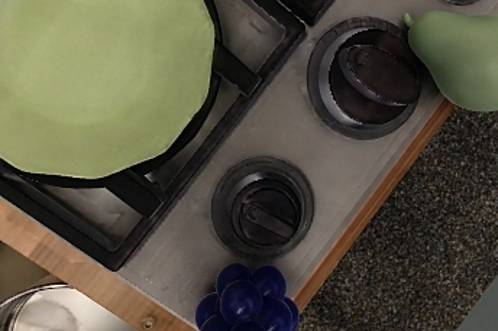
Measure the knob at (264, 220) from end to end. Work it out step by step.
Physical size ~ 3.5 cm
Edges: (264, 172), (264, 250)
Size in the image = 250 - 172 = 78 px
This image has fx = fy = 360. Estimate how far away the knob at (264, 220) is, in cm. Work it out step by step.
Depth = focal length * physical size / size in the image = 360 * 3.5 / 78 = 16.2 cm
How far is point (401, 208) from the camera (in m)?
0.768
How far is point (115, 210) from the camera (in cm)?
16.2
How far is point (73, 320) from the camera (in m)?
0.220
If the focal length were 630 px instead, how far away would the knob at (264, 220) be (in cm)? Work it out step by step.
Depth = focal length * physical size / size in the image = 630 * 3.5 / 78 = 28.3 cm
